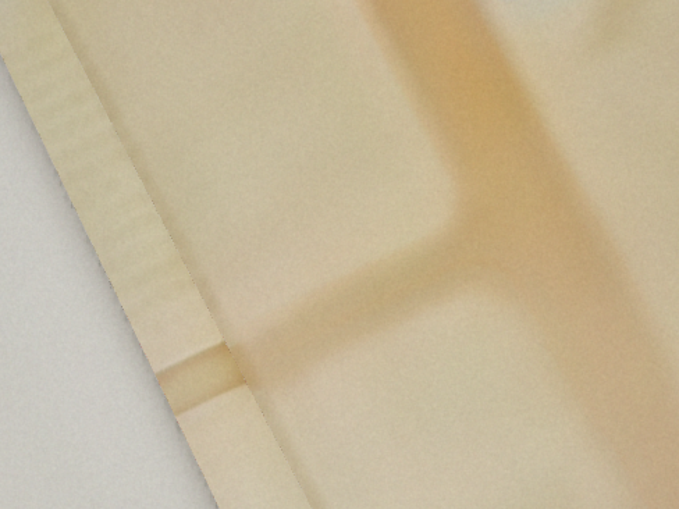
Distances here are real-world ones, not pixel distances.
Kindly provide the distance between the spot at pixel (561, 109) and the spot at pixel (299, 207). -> 1.9 in.
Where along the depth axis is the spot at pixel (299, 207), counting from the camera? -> 17.0 in.
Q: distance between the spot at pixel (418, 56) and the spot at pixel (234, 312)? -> 2.2 in.
